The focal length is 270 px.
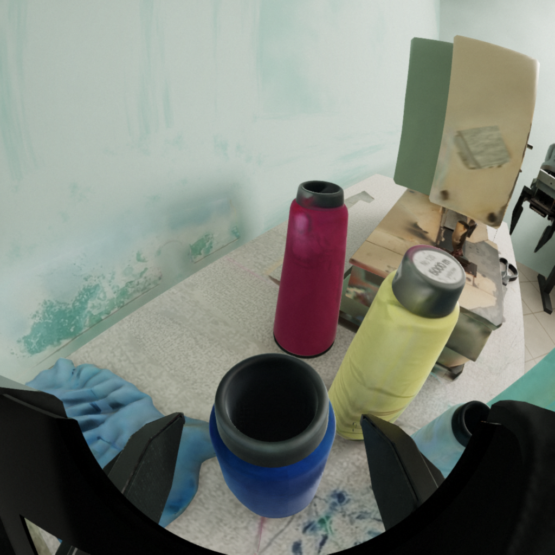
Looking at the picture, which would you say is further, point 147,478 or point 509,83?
point 509,83

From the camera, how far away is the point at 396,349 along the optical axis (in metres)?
0.13

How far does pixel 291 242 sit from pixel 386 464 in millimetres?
173

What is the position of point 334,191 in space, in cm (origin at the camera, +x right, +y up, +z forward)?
(4.6, 6.9, 20.7)

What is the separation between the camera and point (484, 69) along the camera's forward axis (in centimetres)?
12.4

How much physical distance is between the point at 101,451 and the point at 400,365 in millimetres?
249

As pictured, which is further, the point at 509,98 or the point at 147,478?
the point at 509,98

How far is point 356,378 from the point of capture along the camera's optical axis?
0.535 feet

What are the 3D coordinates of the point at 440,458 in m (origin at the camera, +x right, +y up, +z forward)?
(0.098, -0.109, 0.117)

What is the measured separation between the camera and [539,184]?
0.814 feet

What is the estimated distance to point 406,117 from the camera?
8.14 inches

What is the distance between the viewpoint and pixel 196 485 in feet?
0.55

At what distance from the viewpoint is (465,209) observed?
7.94 inches

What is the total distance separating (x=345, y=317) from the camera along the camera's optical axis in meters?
0.30

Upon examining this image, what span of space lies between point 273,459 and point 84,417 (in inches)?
9.02

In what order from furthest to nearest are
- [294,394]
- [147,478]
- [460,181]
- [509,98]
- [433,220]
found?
[433,220] > [460,181] > [509,98] > [294,394] > [147,478]

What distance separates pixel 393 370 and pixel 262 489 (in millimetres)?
97
